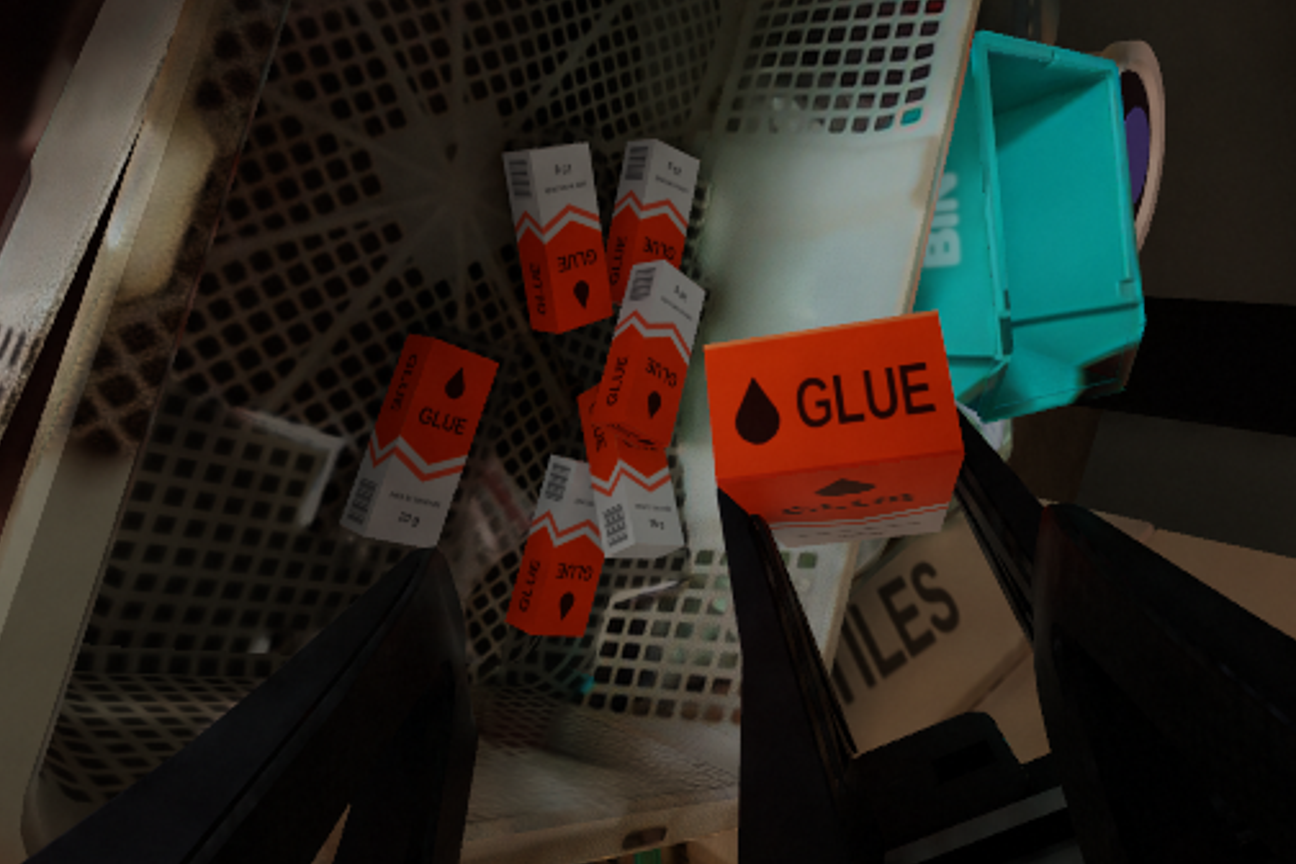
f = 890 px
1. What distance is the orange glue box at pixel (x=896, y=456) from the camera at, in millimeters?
133 millimeters
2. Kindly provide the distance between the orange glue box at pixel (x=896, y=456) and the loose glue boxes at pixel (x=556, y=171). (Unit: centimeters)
34.2 centimeters
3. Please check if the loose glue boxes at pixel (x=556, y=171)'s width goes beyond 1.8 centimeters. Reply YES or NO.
YES
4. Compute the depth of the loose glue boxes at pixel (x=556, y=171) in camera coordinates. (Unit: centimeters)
44.3 centimeters
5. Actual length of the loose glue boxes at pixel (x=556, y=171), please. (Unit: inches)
3.7 inches
